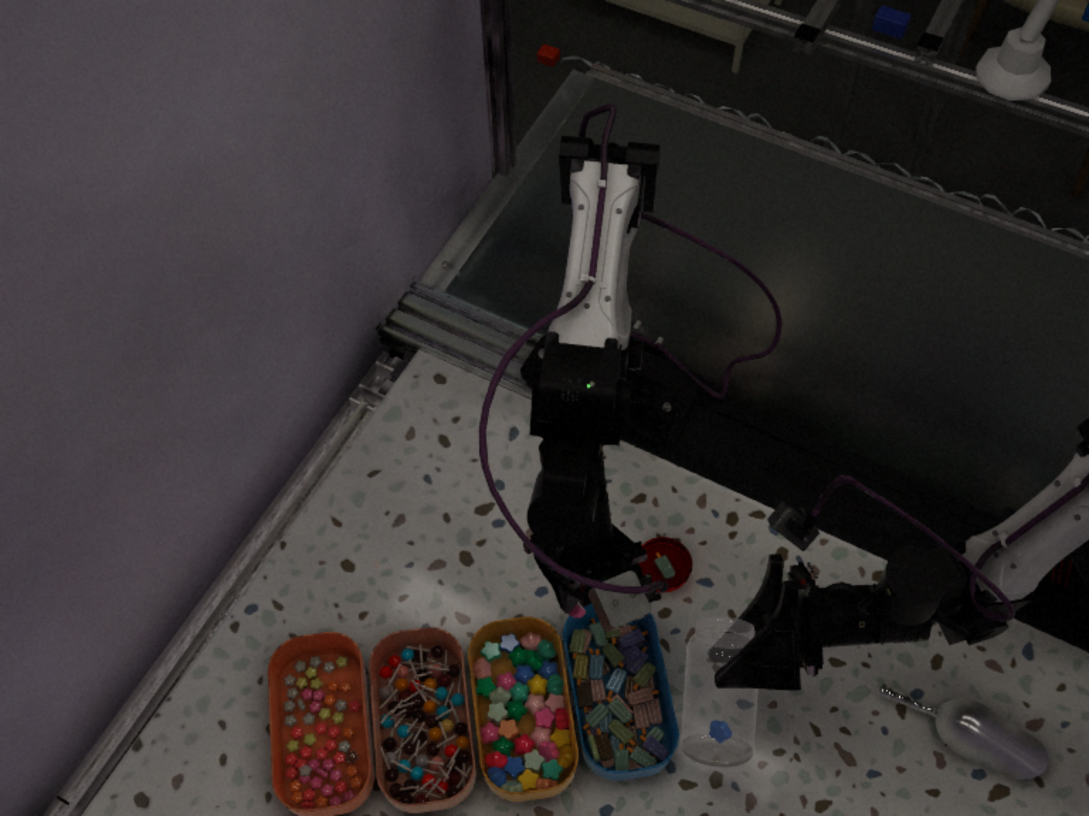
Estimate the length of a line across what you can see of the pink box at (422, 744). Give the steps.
True span ≈ 19.4 cm
Edge pixels: (410, 629), (430, 811)
Span in the image = √((430 − 410)² + (811 − 629)²) = 183 px
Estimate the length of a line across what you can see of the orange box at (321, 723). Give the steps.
True span ≈ 10.4 cm
Edge pixels: (269, 726), (369, 722)
Span in the image = √((369 − 269)² + (726 − 722)²) = 100 px
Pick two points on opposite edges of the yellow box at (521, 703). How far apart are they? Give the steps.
True span ≈ 19.4 cm
Edge pixels: (509, 619), (535, 798)
Span in the image = √((535 − 509)² + (798 − 619)²) = 181 px
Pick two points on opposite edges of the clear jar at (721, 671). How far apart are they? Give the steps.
True span ≈ 14.2 cm
Edge pixels: (716, 766), (725, 618)
Span in the image = √((725 − 716)² + (766 − 618)²) = 148 px
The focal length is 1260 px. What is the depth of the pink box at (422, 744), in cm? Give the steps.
Distance from the camera = focal length × true span ÷ span in the image = 1260 × 19.4 ÷ 183 = 133.6 cm
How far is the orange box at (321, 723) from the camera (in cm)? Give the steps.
Distance from the camera = focal length × true span ÷ span in the image = 1260 × 10.4 ÷ 100 = 131.0 cm
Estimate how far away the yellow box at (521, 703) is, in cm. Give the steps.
Distance from the camera = focal length × true span ÷ span in the image = 1260 × 19.4 ÷ 181 = 135.0 cm
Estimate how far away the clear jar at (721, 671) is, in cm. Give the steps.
Distance from the camera = focal length × true span ÷ span in the image = 1260 × 14.2 ÷ 148 = 120.9 cm
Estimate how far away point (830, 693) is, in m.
1.36
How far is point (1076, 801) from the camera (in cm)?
129.7
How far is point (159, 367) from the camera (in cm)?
120.3
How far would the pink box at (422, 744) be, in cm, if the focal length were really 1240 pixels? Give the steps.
Distance from the camera = focal length × true span ÷ span in the image = 1240 × 19.4 ÷ 183 = 131.5 cm
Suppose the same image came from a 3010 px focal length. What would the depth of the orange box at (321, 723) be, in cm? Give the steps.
Distance from the camera = focal length × true span ÷ span in the image = 3010 × 10.4 ÷ 100 = 313.0 cm
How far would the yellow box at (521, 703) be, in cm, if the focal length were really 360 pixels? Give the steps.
Distance from the camera = focal length × true span ÷ span in the image = 360 × 19.4 ÷ 181 = 38.6 cm
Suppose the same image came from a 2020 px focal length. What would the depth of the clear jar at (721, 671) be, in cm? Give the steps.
Distance from the camera = focal length × true span ÷ span in the image = 2020 × 14.2 ÷ 148 = 193.8 cm
